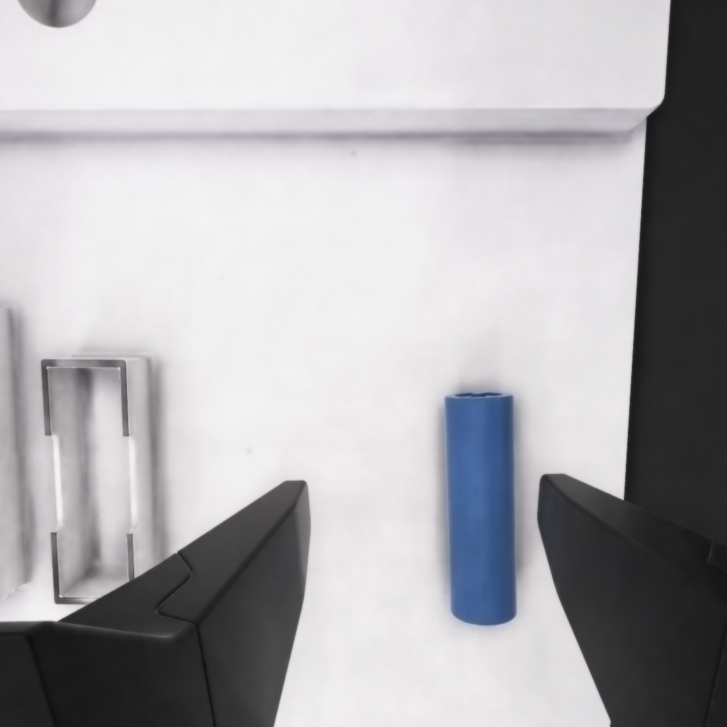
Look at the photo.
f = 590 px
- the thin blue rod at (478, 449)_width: 14 millimeters.
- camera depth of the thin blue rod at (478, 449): 122 millimeters.
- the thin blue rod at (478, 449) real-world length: 50 millimeters.
